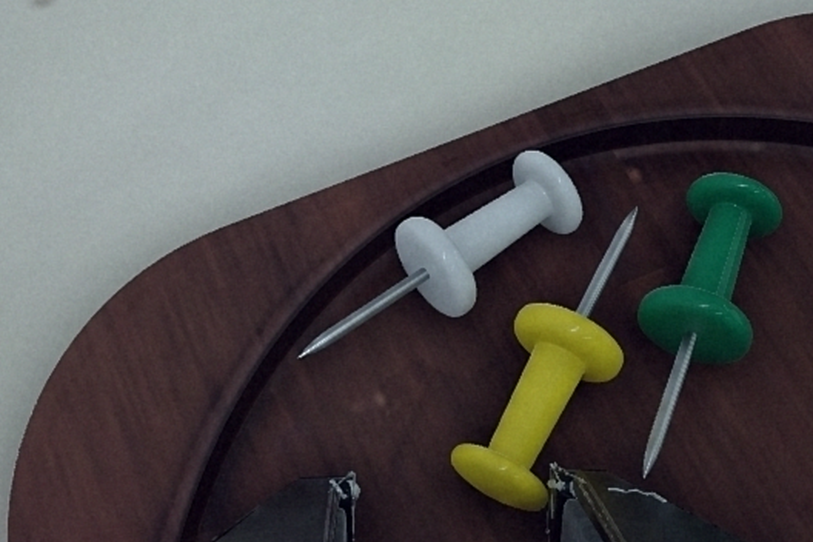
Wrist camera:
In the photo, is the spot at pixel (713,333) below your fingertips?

No.

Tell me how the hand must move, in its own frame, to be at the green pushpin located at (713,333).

18 mm right; 9 mm up; 8 mm forward.

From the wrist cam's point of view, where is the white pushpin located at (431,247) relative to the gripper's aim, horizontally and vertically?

1 mm left; 14 mm up.

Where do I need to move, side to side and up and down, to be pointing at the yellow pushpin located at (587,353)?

9 mm right; 8 mm up.

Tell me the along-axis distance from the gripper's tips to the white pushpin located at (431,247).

11 mm.

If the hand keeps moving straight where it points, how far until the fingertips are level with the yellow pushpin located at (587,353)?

5 mm.

